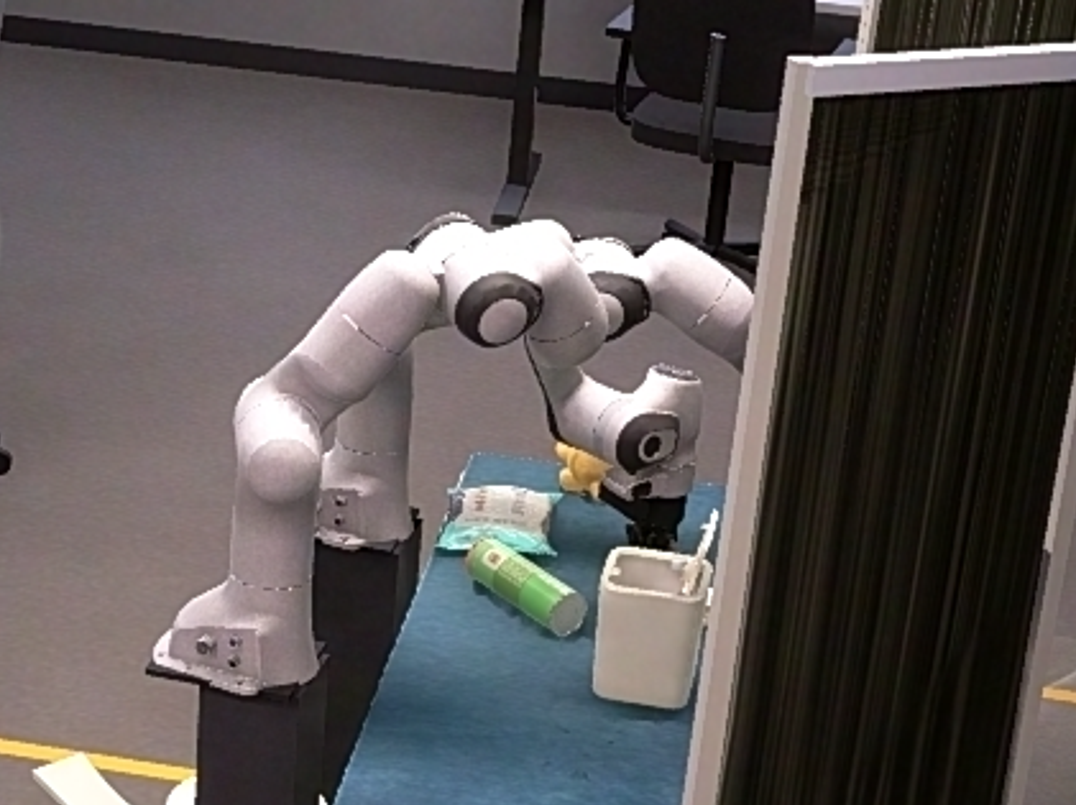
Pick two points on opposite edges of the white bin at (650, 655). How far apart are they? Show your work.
Real size ≈ 14.0 cm
Edges: (600, 595), (704, 612)
Size in the image = √((704 − 600)² + (612 − 595)²) = 105 px
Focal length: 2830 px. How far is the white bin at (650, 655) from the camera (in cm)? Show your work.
Depth = focal length × real size ÷ size in the image = 2830 × 14.0 ÷ 105 = 377.3 cm
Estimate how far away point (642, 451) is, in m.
3.910
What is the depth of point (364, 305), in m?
3.600
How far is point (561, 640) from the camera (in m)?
3.999
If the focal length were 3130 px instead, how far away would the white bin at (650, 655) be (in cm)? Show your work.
Depth = focal length × real size ÷ size in the image = 3130 × 14.0 ÷ 105 = 417.3 cm
